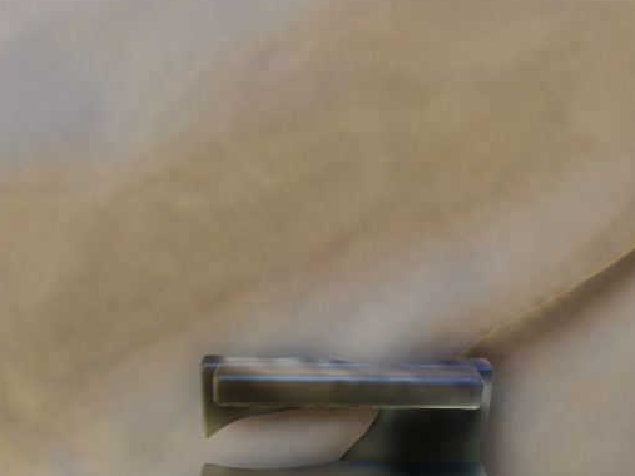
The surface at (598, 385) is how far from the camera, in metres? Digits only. 0.090
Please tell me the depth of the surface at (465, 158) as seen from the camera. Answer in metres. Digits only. 0.076
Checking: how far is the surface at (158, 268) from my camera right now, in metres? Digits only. 0.078
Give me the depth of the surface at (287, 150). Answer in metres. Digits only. 0.072
